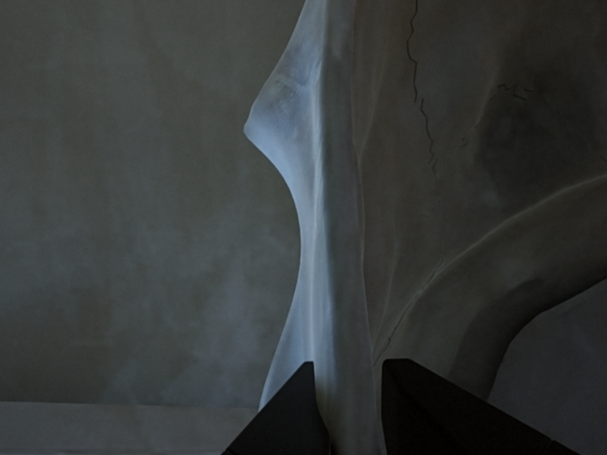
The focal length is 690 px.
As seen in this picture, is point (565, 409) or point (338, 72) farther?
point (565, 409)

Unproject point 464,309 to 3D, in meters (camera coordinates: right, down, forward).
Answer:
(0.063, 0.032, 0.273)

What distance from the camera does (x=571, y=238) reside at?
0.256m

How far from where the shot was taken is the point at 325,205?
0.275 feet

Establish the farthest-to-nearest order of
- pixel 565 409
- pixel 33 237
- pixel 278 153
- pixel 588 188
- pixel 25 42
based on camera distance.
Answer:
pixel 33 237 → pixel 25 42 → pixel 565 409 → pixel 588 188 → pixel 278 153

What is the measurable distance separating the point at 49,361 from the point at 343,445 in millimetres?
473

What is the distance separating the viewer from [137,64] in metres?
0.419

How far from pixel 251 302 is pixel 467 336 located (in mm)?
259

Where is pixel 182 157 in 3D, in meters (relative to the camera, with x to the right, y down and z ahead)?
(-0.080, -0.046, 0.453)

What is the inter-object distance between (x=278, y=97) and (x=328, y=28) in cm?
2.2

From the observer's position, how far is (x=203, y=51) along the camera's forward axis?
16.72 inches

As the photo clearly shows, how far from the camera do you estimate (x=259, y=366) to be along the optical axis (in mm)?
545

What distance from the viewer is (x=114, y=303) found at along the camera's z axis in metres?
0.491

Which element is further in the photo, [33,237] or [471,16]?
[33,237]

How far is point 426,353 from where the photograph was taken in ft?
0.932

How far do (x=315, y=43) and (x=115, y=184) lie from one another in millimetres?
372

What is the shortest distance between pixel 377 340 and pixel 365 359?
0.466 ft

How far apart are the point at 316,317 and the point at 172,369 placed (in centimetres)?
46.2

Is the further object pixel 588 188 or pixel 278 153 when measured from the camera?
pixel 588 188

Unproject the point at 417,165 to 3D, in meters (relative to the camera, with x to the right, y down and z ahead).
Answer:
(0.029, -0.016, 0.173)

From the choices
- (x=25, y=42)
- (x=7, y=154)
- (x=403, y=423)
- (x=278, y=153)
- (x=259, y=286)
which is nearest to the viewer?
(x=403, y=423)

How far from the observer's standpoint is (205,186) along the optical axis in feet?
1.529

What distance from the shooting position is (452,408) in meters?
0.082
